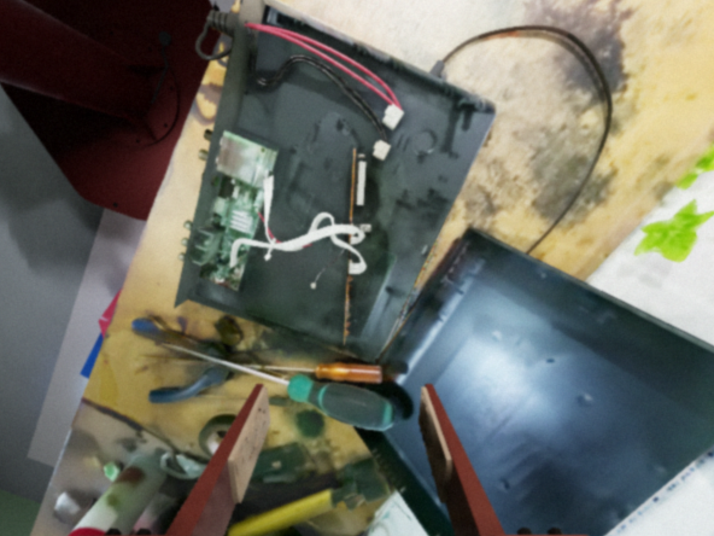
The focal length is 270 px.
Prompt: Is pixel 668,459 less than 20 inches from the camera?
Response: yes

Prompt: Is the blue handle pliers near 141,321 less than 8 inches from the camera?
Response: no

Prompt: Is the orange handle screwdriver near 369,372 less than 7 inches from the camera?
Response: no

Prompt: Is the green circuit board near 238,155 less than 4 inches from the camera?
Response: no

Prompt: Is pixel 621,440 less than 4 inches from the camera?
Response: no

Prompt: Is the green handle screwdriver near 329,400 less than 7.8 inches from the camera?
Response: no

